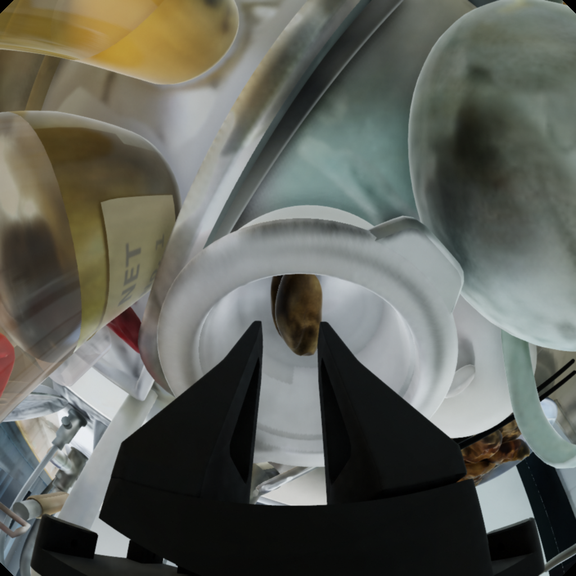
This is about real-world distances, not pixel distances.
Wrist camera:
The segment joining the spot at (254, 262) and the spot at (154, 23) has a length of 3.4 inches.
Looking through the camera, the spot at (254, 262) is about 3.0 inches away.
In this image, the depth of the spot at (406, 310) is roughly 3.0 inches.
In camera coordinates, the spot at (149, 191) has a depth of 4.0 inches.
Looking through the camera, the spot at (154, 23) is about 1.9 inches away.
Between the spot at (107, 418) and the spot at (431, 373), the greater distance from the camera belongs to the spot at (107, 418).
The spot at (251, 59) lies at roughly 3.9 inches from the camera.
